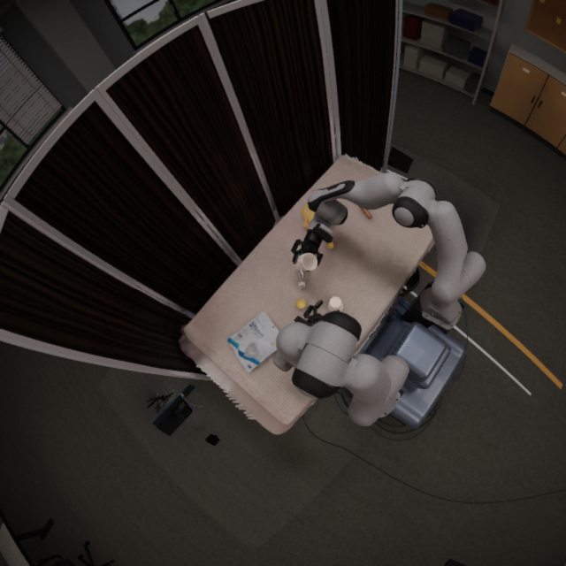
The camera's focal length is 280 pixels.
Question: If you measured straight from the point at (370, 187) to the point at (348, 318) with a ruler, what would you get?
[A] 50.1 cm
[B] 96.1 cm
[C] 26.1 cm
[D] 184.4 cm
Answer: [A]

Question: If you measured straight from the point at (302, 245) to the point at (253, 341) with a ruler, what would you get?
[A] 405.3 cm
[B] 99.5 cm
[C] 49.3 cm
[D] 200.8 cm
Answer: [C]

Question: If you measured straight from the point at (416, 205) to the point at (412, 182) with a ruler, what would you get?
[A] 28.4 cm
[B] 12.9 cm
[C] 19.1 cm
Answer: [B]

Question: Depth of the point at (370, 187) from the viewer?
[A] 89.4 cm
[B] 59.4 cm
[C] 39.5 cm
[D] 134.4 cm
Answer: [A]

